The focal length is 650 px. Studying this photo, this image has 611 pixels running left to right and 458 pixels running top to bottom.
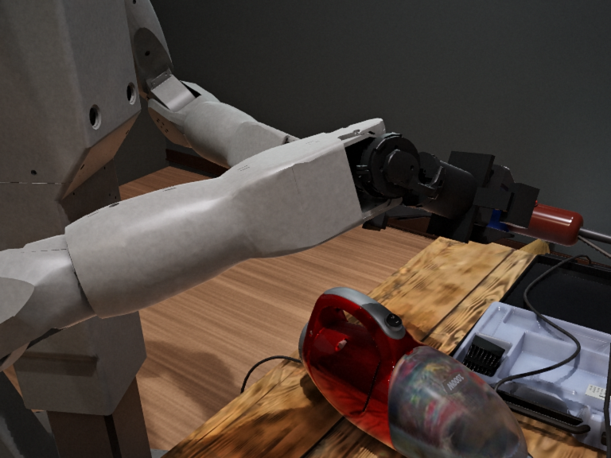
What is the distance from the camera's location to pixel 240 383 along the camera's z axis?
2127 millimetres

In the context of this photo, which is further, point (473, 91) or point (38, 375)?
point (473, 91)

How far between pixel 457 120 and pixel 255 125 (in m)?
1.819

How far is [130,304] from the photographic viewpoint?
0.607 m

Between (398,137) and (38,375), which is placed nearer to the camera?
(398,137)

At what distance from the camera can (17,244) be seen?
3.047ft

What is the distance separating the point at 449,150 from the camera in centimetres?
275.7

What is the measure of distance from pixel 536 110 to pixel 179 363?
1606 millimetres

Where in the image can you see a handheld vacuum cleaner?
(426,408)

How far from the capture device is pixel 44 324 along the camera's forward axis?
0.582 m

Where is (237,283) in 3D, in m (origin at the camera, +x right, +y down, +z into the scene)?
(-0.281, 0.225, 2.701)

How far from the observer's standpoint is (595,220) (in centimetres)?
248.2

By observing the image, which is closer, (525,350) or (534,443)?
(534,443)

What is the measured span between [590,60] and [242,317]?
1.554 meters

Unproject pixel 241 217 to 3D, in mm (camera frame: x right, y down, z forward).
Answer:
(-60, -11, 615)

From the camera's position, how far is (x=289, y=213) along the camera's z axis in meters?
0.624

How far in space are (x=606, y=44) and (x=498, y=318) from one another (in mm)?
1559

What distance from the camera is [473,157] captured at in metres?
0.743
